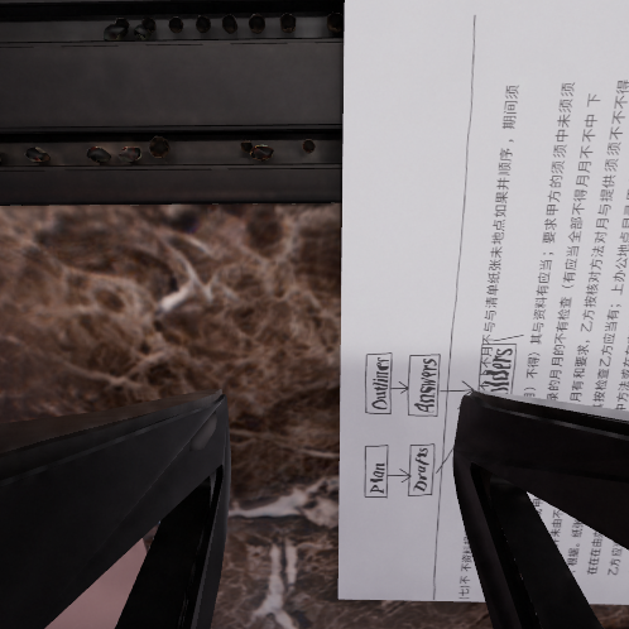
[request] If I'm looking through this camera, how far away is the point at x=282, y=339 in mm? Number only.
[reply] 146
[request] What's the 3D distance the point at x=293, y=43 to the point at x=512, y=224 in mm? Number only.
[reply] 73
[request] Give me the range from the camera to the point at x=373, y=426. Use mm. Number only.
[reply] 150
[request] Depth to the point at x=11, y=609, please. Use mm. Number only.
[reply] 26
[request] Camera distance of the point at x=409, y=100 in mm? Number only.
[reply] 124
